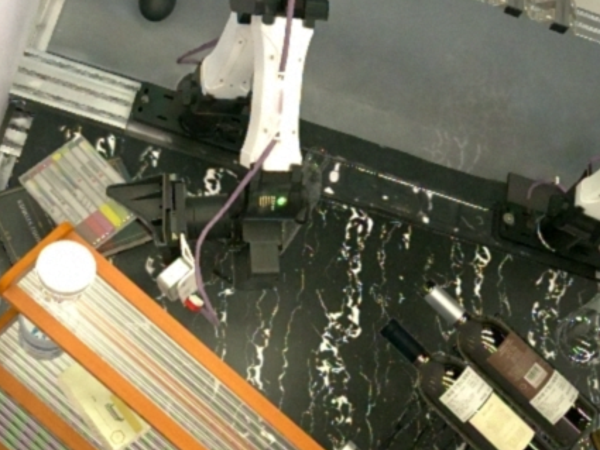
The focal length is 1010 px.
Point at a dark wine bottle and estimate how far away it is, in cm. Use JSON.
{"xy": [523, 445], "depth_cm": 131.4}
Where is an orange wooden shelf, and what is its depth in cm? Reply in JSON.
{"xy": [225, 432], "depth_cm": 108.7}
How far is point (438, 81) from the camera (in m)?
1.78
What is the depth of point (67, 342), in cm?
107.1
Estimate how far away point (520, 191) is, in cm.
171.8
